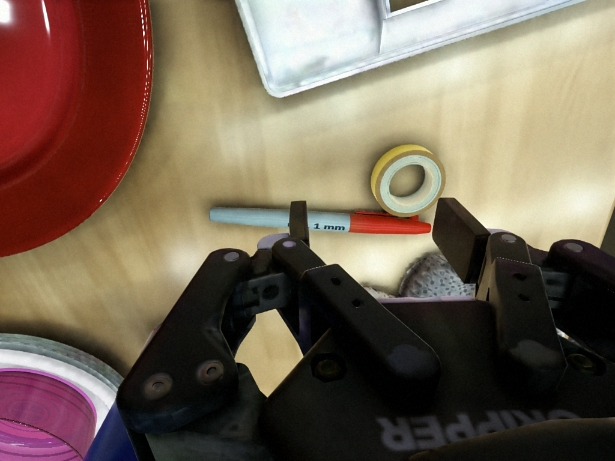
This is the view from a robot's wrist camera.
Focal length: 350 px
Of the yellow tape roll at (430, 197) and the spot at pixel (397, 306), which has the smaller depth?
the spot at pixel (397, 306)
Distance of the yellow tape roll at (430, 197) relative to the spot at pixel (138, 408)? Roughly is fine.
around 19 centimetres
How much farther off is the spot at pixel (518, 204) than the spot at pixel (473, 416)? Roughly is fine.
around 17 centimetres
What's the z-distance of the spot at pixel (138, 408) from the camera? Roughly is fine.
around 7 centimetres
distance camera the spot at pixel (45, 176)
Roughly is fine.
around 19 centimetres
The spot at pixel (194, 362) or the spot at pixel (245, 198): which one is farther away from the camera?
the spot at pixel (245, 198)
